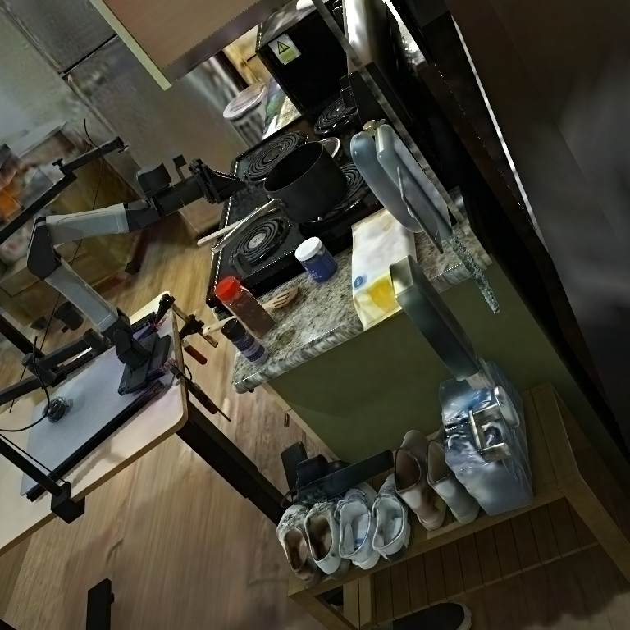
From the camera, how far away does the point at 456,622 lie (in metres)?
2.042

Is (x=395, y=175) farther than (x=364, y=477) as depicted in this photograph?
No

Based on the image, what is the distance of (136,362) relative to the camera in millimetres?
2107

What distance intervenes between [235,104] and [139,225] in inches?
79.10

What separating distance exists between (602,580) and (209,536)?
142.3cm

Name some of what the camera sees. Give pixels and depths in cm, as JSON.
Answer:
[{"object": "white trainer", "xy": [387, 543], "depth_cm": 171.8}, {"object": "wooden cabinet door", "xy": [157, 71], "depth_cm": 143.9}, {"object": "spice jar", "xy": [261, 323], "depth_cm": 185.7}, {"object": "small jar", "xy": [261, 352], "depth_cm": 178.7}, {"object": "black pot", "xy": [301, 192], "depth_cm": 192.3}]

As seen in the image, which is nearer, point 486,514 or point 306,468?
point 486,514

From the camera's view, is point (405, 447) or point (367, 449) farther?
point (367, 449)

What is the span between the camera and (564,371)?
1.841 m

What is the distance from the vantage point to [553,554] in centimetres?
180.6

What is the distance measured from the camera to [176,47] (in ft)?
4.639

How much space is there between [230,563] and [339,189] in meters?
1.402

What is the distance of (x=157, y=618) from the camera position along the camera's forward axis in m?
2.766

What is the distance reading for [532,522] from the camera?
1894mm

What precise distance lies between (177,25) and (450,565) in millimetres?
1319

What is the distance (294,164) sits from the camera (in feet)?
6.778

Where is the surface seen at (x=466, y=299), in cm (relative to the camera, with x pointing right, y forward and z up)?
(31.3, 172.5, 3.1)

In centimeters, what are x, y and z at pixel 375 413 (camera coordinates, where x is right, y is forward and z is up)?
(13.9, 192.2, -22.8)
